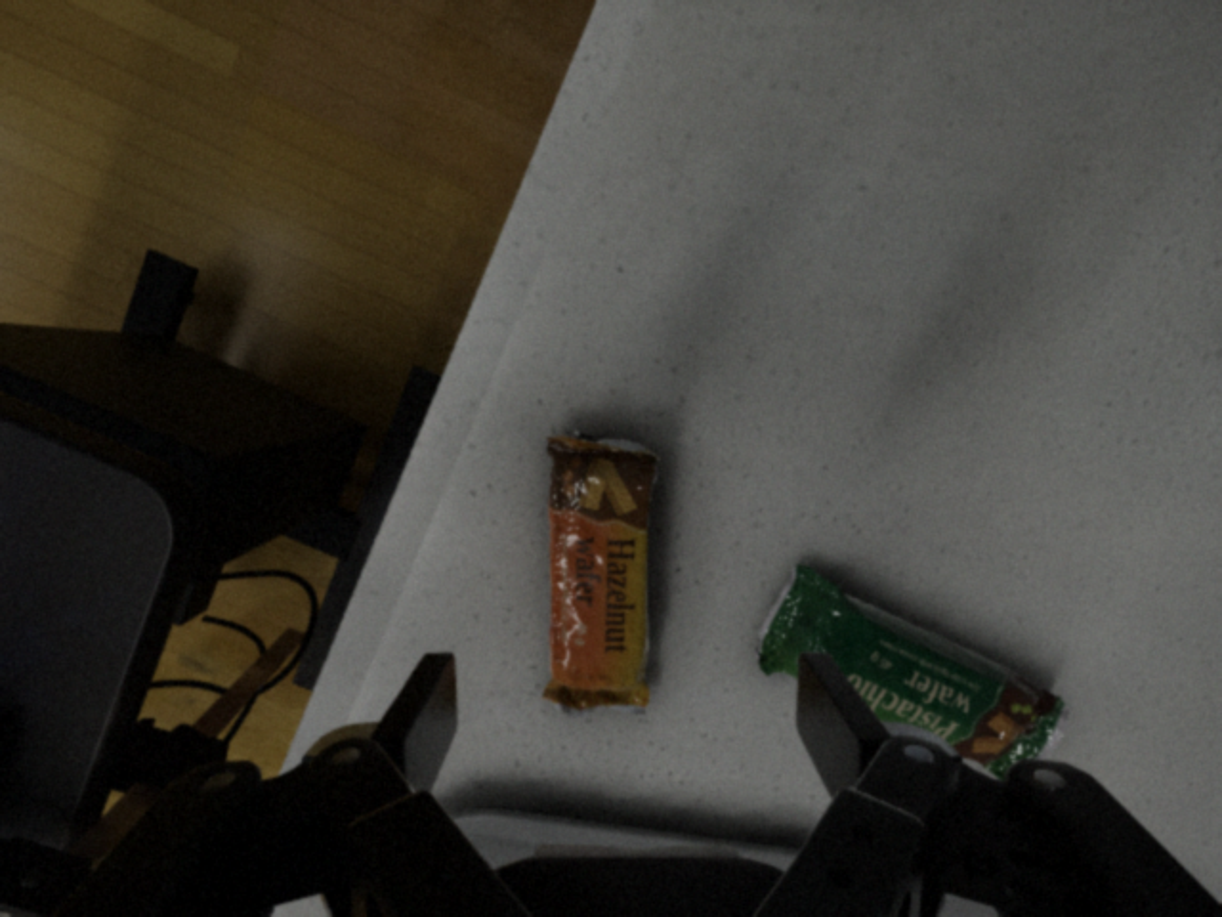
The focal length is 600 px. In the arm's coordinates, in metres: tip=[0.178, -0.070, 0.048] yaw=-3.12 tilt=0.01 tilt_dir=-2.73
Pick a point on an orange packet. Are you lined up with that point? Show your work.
Orange packet: at (613, 644)
Going straight down, the gripper lands at: (618, 566)
Gap right in the image ≈ -0.003 m
Gap up in the image ≈ -0.033 m
Image right, in the arm's axes = (cos(yaw), sin(yaw)) = (cos(-3.12), sin(-3.12)) = (-1.000, -0.022)
Image up, in the arm's axes = (-sin(yaw), cos(yaw)) = (0.022, -1.000)
Move = gap right * image right + gap up * image up = -0.003 * (-1.000, -0.022) + (-0.033) * (0.022, -1.000) = (0.002, 0.033) m
Target = tip + move = (0.178, -0.070) + (0.002, 0.033) = (0.180, -0.037) m
Length of the move = sqrt(0.002^2 + 0.033^2) = 0.033 m
Lined up (within 0.02 m)? 0.033 >= 0.02, so no
